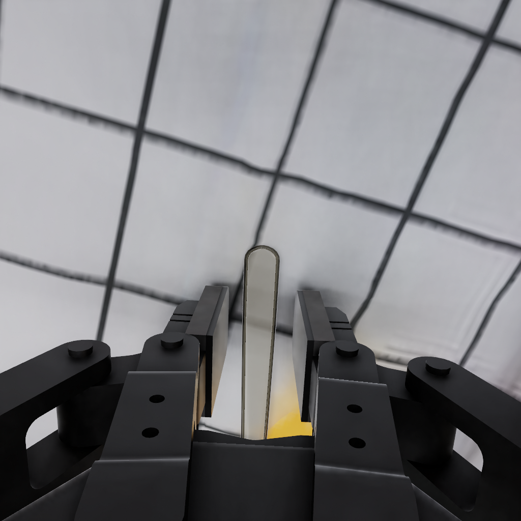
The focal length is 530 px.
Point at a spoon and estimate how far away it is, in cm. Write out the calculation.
Location: (255, 384)
Opposite edges: (242, 341), (274, 343)
Span in pixels = √((274 − 242)² + (343 − 341)²) = 32 px
True span ≈ 1.0 cm
Depth = focal length × true span / span in pixels = 530 × 1.0 / 32 = 16.6 cm
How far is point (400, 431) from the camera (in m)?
0.110
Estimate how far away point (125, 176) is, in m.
0.144
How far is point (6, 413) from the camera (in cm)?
8.9
